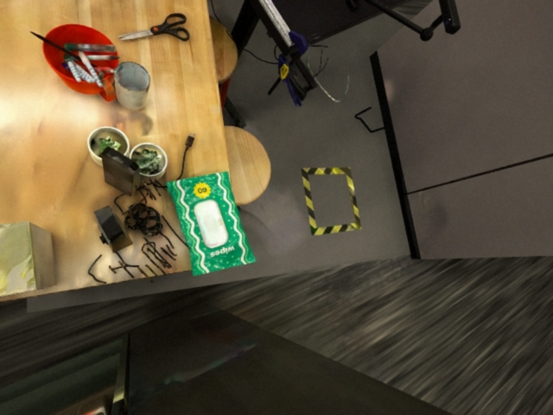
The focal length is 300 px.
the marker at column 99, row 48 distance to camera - 666 mm
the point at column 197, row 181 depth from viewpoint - 759 mm
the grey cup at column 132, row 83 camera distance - 746 mm
